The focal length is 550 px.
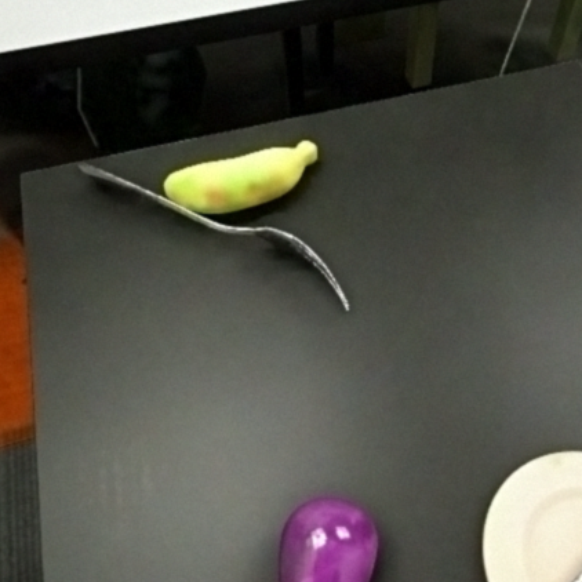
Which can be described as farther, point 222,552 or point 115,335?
point 115,335

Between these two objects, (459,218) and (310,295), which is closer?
(310,295)

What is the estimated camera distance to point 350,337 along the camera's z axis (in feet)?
0.96

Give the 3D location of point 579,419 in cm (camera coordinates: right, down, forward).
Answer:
(14.2, 6.3, 25.6)

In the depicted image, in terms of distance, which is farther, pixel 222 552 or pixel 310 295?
pixel 310 295

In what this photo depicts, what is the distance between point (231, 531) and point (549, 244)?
23.8cm

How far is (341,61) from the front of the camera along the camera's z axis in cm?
167.0

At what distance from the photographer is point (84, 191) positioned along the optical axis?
0.36 meters

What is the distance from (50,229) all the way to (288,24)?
42.6 cm

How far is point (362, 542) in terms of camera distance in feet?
0.66

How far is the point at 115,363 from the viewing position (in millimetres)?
292

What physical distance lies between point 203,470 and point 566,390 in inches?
7.22

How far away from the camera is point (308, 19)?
0.66 m

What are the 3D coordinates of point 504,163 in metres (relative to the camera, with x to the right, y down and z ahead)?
(0.138, -0.082, 0.359)

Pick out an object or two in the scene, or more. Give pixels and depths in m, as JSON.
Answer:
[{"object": "yellow banana toy", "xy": [189, 191], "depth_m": 0.330}, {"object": "silver utensil", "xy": [283, 243], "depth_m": 0.320}]

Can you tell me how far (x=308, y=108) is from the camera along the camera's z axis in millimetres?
1560

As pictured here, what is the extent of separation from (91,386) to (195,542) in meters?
0.10

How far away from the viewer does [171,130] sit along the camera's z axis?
4.726ft
